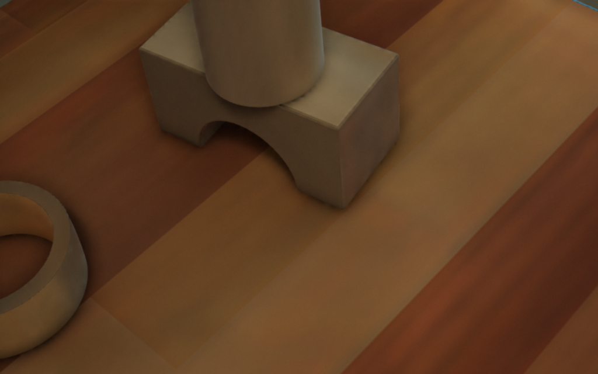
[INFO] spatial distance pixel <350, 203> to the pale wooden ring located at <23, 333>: 8.5 centimeters
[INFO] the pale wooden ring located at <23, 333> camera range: 21.8 centimeters
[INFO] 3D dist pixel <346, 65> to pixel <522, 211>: 5.6 centimeters
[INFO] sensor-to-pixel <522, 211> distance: 23.9 centimeters
